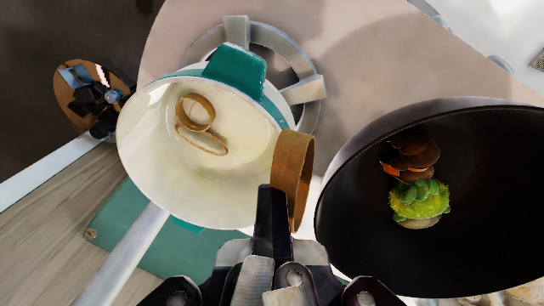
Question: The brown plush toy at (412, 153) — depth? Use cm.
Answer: 17.3 centimetres

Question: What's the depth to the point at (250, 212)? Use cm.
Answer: 20.1 centimetres

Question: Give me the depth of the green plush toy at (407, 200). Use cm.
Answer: 19.2 centimetres

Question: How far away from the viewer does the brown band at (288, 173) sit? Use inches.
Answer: 3.8 inches

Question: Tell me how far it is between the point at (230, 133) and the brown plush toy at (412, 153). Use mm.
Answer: 145 millimetres

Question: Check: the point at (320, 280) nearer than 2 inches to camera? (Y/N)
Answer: N

